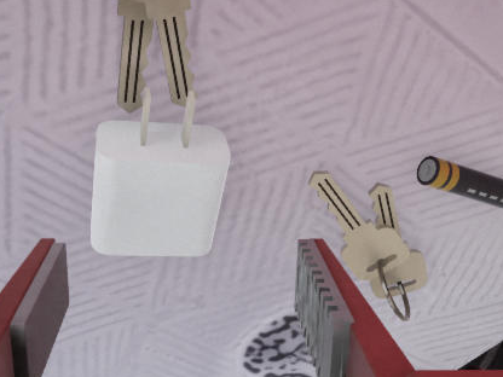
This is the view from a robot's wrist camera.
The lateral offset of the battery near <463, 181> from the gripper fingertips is 0.10 m right.
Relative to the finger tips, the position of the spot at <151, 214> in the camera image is higher.
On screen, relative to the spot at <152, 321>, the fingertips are higher.
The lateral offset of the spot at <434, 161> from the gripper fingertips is 0.09 m right.
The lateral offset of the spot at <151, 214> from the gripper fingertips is 0.01 m left.
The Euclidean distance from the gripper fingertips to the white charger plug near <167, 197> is 0.03 m.
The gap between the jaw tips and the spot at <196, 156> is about 0.04 m.
